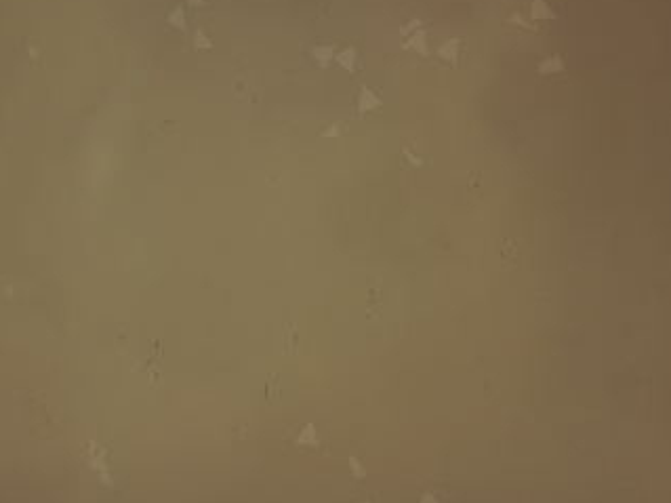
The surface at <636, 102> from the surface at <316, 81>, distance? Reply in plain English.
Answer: A string stretched from the surface at <636, 102> to the surface at <316, 81> would measure 11 mm.
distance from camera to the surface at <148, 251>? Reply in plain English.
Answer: Measured from the camera, the surface at <148, 251> is 55 mm away.
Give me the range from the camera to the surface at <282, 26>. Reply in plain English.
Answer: In this image, the depth of the surface at <282, 26> is roughly 51 mm.
